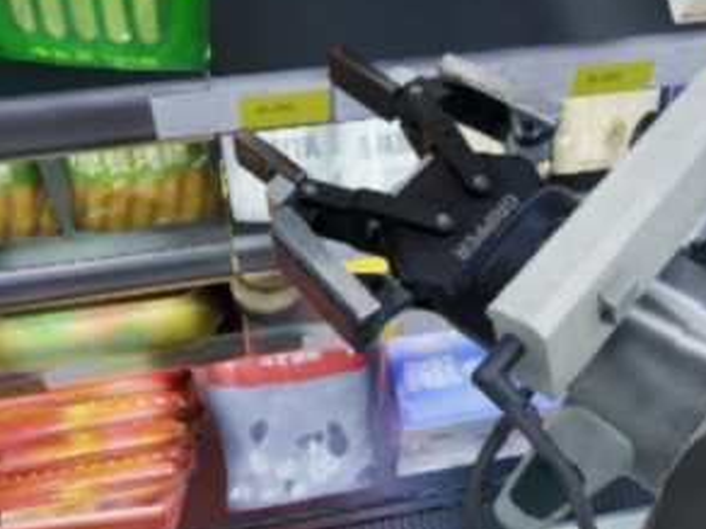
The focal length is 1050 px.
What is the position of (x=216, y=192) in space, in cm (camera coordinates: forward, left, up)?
(76.7, 9.5, 5.1)

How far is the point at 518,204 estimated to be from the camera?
437 mm

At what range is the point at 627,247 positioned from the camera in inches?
12.83

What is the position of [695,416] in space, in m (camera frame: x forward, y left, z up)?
(0.364, -0.123, -0.055)

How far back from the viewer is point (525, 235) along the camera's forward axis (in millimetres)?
399

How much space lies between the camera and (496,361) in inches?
12.29

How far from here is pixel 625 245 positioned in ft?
1.062

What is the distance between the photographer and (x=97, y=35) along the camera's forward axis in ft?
1.733

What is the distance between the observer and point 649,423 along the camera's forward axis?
37.3cm

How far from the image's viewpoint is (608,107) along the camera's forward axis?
76.4 cm

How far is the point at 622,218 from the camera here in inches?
12.86

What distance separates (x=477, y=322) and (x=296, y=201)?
0.300ft

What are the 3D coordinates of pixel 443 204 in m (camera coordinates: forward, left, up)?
(0.437, -0.039, 0.025)
